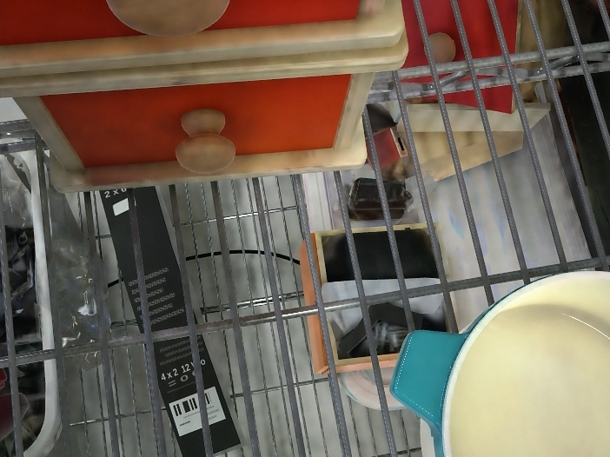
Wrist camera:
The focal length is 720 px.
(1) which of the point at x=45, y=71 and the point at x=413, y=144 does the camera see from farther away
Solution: the point at x=413, y=144
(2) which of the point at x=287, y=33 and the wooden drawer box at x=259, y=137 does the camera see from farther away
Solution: the wooden drawer box at x=259, y=137
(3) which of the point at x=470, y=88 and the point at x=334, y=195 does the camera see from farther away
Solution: the point at x=334, y=195
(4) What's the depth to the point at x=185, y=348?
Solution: 78.8 centimeters
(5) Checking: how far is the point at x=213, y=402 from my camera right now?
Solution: 77.4 centimeters
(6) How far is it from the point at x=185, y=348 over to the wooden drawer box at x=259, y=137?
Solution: 50.5 centimeters
